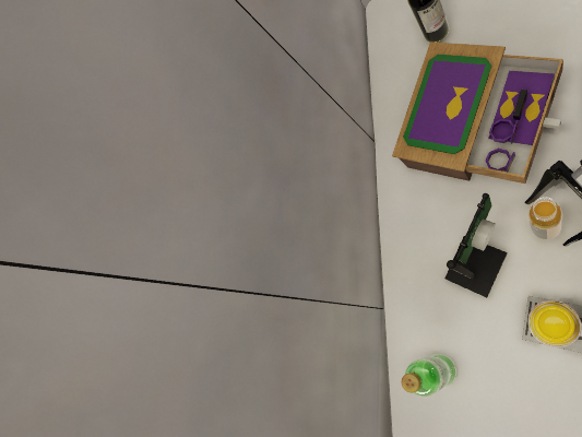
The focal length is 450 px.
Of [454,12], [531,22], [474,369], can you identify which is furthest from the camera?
[454,12]

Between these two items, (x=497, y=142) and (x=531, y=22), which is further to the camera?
(x=531, y=22)

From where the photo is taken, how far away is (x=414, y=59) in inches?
43.14

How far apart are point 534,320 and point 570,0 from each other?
2.351ft

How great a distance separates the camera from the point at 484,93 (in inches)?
35.24

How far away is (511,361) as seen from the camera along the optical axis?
2.849ft

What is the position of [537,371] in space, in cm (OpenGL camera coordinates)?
(46.8, -29.0, -84.3)

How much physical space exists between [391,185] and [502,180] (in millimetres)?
241

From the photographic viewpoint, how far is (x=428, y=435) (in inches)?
36.12

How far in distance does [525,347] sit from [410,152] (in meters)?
0.446

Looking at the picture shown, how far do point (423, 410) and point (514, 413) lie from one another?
17.4 cm

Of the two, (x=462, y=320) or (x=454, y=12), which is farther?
(x=454, y=12)

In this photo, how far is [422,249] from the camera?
3.272 ft

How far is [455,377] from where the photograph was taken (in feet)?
2.994

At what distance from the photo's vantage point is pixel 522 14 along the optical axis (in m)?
0.986

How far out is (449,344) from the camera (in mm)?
931

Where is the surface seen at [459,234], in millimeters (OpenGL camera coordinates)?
(364, -34, -964)
